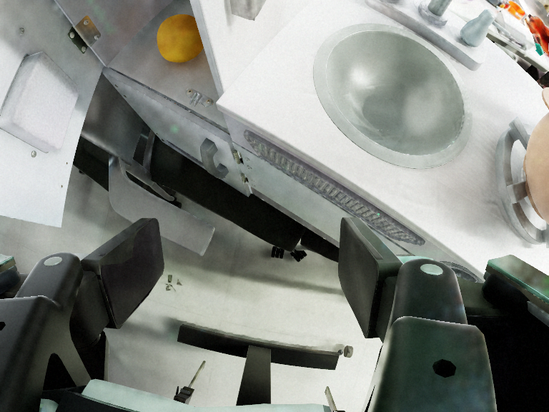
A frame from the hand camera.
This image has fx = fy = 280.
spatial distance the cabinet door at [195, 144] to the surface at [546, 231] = 47.3 centimeters
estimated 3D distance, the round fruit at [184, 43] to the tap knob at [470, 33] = 32.5 centimeters
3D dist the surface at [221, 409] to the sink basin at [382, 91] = 32.1 centimeters
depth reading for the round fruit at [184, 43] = 27.6 centimeters
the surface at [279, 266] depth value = 105.3 centimeters
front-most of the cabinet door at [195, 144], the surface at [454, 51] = the surface at [454, 51]
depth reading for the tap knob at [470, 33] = 20.2 centimeters
